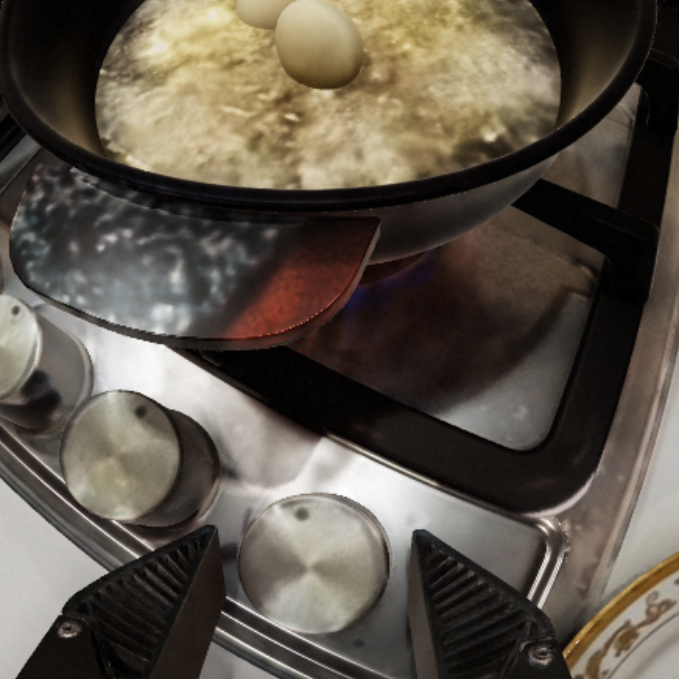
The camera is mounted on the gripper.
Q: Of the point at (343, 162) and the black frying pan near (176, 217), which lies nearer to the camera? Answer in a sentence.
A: In the comparison between the point at (343, 162) and the black frying pan near (176, 217), the closer to the camera is the black frying pan near (176, 217).
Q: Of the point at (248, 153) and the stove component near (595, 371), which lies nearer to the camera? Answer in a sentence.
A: In the comparison between the point at (248, 153) and the stove component near (595, 371), the closer to the camera is the point at (248, 153).
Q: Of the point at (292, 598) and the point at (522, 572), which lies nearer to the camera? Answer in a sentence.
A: In the comparison between the point at (292, 598) and the point at (522, 572), the closer to the camera is the point at (292, 598).
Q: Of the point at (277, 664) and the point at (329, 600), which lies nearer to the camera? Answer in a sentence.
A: In the comparison between the point at (277, 664) and the point at (329, 600), the closer to the camera is the point at (329, 600).
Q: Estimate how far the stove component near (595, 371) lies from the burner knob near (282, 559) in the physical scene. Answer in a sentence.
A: The vector from the burner knob near (282, 559) to the stove component near (595, 371) has a length of 11.8 cm.
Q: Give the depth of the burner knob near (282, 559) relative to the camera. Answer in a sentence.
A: Along the camera's viewing axis, the burner knob near (282, 559) is 13.6 cm out.
